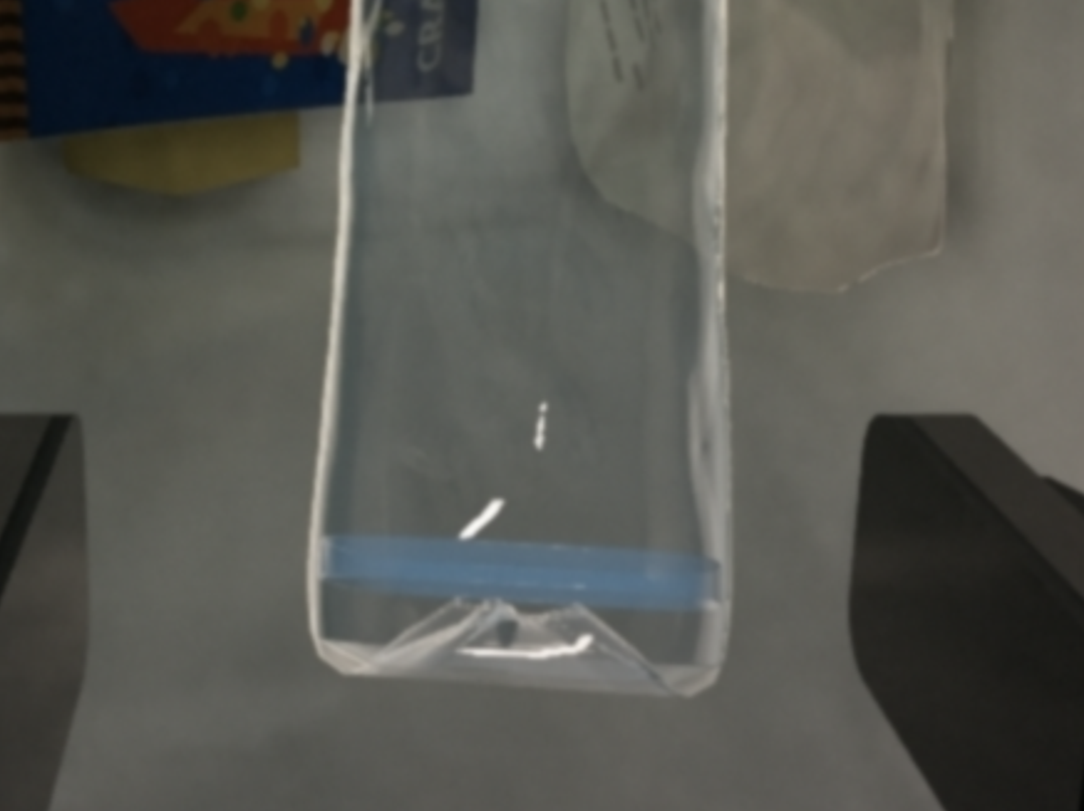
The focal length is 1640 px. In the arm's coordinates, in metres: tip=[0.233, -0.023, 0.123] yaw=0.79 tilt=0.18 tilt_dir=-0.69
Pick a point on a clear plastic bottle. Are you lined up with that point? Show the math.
Clear plastic bottle: at (554, 16)
Where the gripper would land: (387, 44)
Error right in the image: about 0.023 m
Error up in the image: about 0.006 m
Image right, in the arm's axes = (cos(yaw), sin(yaw)) = (cos(0.79), sin(0.79)) = (0.704, 0.710)
Image up, in the arm's axes = (-sin(yaw), cos(yaw)) = (-0.710, 0.704)
Move = error right * image right + error up * image up = 0.023 * (0.704, 0.710) + 0.006 * (-0.710, 0.704) = (0.012, 0.021) m
New position = tip + move = (0.233, -0.023) + (0.012, 0.021) = (0.245, -0.002) m
Length of the move = sqrt(0.012^2 + 0.021^2) = 0.024 m
Lined up (within 0.02 m)? 0.024 >= 0.02, so no
